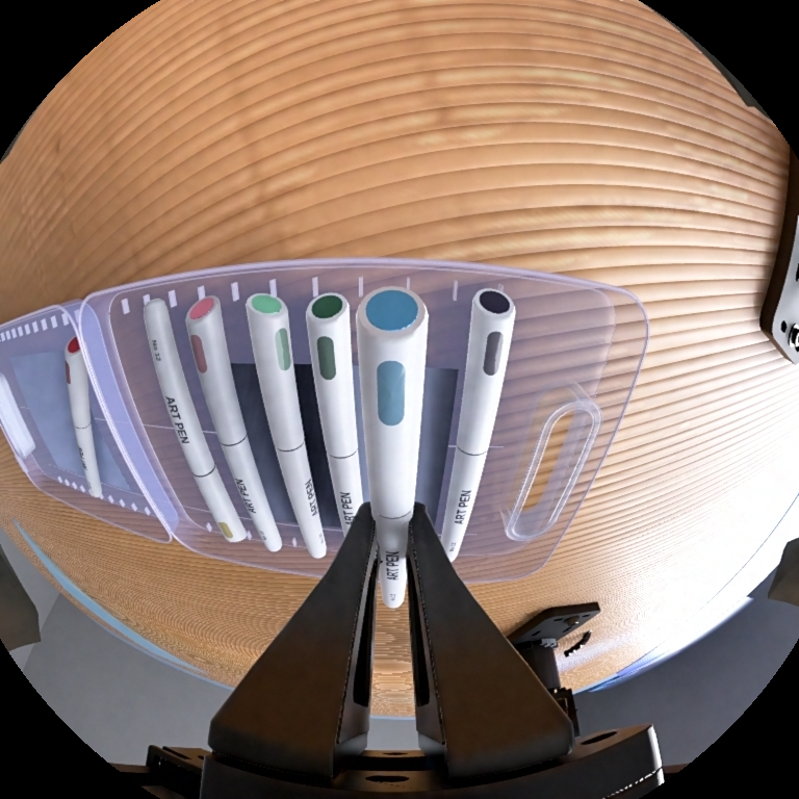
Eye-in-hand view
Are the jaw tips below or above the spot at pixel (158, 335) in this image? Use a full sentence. The jaw tips appear below the spot at pixel (158, 335) in the image.
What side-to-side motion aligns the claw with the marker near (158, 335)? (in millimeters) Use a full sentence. Relative to the jaws, the side-to-side position of the marker near (158, 335) is 84 mm left.
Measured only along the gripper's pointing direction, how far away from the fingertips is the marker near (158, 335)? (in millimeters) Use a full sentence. For the fingertips to be even with the marker near (158, 335), the arm must advance 28 mm.
